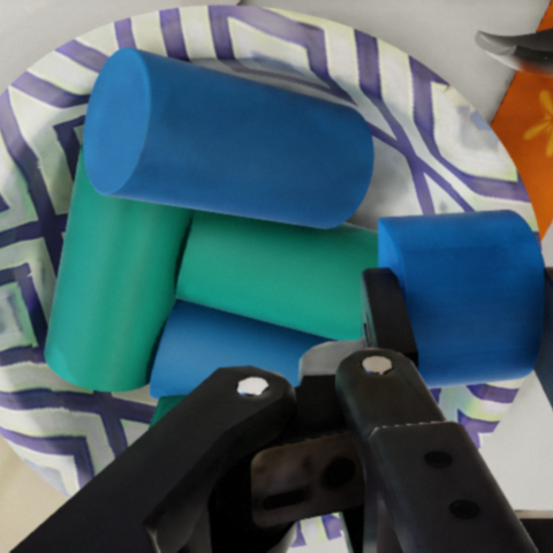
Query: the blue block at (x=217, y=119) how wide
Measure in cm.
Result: 3.0
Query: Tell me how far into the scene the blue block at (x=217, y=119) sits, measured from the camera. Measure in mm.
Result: 175
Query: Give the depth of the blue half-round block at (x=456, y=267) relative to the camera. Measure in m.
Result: 0.163
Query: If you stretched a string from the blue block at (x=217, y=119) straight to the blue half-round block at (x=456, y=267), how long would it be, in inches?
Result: 2.2
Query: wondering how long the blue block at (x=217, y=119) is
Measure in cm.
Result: 6.5
